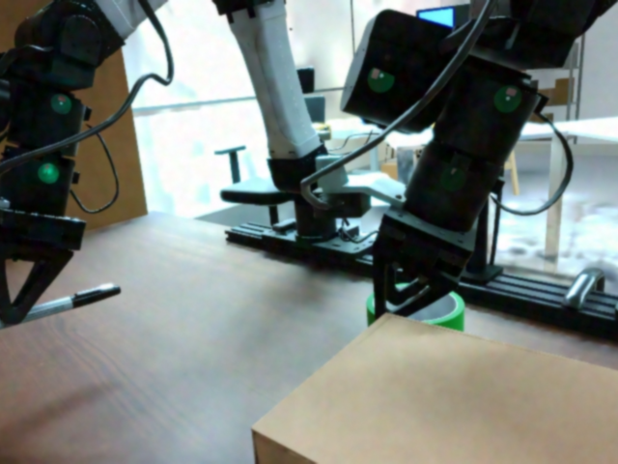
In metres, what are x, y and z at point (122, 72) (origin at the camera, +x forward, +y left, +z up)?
(0.999, 0.407, 0.346)

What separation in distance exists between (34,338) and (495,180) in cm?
53.0

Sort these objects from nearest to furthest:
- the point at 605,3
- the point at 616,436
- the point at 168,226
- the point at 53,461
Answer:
the point at 616,436, the point at 605,3, the point at 53,461, the point at 168,226

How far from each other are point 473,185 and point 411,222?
0.050m

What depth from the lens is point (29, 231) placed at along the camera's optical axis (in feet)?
1.216

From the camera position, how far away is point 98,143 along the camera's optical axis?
0.991 metres

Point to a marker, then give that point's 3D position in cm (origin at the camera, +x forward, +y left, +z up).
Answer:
[58, 308], at (43.4, 23.8, -7.3)

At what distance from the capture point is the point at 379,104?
1.014 ft

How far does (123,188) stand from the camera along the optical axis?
3.459ft

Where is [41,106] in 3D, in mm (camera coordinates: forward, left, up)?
(389, 228, 107)

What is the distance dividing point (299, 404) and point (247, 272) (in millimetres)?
470

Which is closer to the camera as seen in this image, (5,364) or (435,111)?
(435,111)

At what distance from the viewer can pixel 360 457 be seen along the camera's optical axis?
19.9cm

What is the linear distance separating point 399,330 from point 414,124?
13.7cm

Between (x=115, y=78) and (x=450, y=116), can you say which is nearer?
(x=450, y=116)

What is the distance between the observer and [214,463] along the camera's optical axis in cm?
33.5

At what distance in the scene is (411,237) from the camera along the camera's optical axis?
1.077ft

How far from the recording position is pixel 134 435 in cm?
36.9
